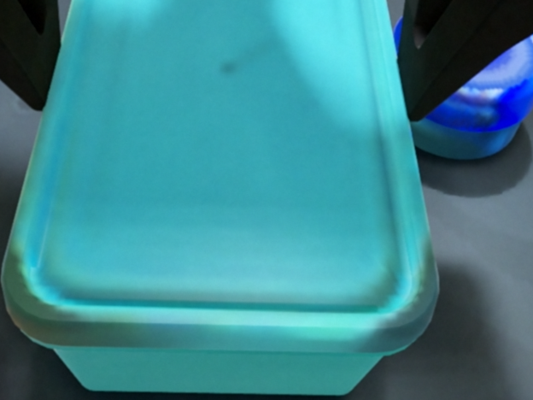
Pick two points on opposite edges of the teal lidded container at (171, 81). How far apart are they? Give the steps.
Real size ≈ 6.7 cm
Opposite edges: (38, 127), (411, 135)
Size in pixels = √((411 - 38)² + (135 - 127)²) = 373 px
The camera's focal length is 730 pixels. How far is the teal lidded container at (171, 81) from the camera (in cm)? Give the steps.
Distance = focal length · real size / size in pixels = 730 · 6.7 / 373 = 13.1 cm
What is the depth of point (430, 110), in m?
0.13
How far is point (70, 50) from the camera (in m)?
0.14
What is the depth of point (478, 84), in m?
0.17
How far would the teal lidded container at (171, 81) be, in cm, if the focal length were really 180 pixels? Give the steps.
Distance = focal length · real size / size in pixels = 180 · 6.7 / 373 = 3.2 cm
